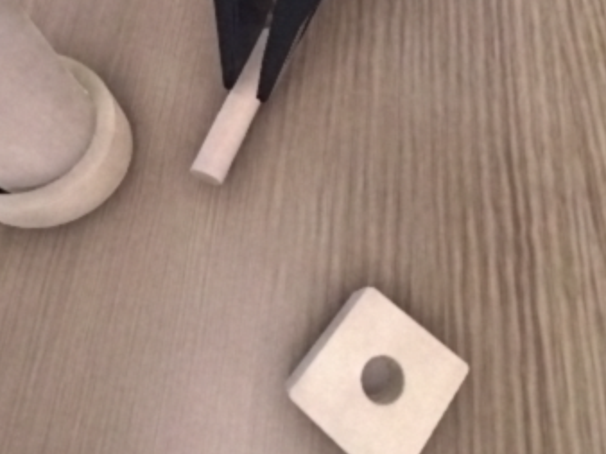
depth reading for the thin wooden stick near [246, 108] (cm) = 12.0
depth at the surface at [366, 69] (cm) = 13.5
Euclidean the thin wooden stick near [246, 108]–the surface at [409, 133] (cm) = 5.0
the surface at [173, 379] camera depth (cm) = 11.4
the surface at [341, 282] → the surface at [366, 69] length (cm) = 6.7
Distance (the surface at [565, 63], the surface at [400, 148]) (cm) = 7.1
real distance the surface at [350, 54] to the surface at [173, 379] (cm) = 10.4
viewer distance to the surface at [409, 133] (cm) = 13.2
